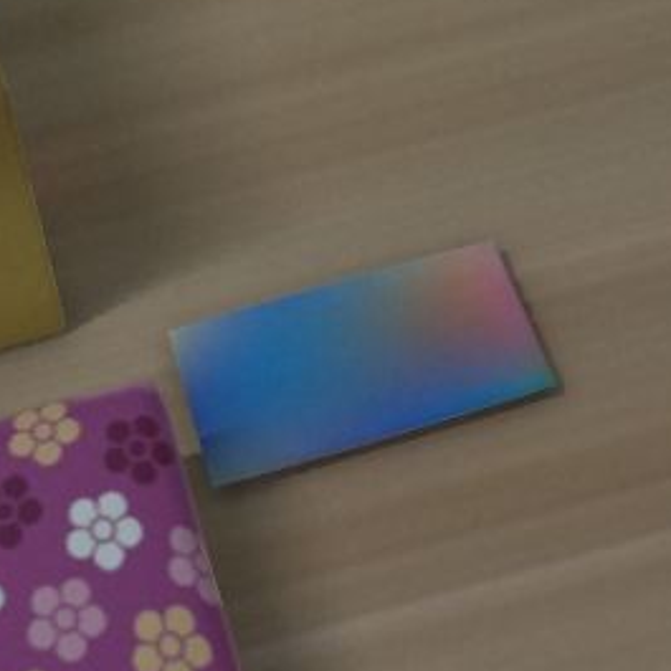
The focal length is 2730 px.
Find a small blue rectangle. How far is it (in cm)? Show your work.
Pixel: (241, 408)
Edges: (190, 409), (523, 313)
Span in pixels = √((523 - 190)² + (409 - 313)²) = 347 px
True span ≈ 12.9 cm
Depth = focal length × true span / span in pixels = 2730 × 12.9 / 347 = 101.5 cm
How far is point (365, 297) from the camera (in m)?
1.037
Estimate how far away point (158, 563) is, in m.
0.884
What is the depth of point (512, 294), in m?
1.034
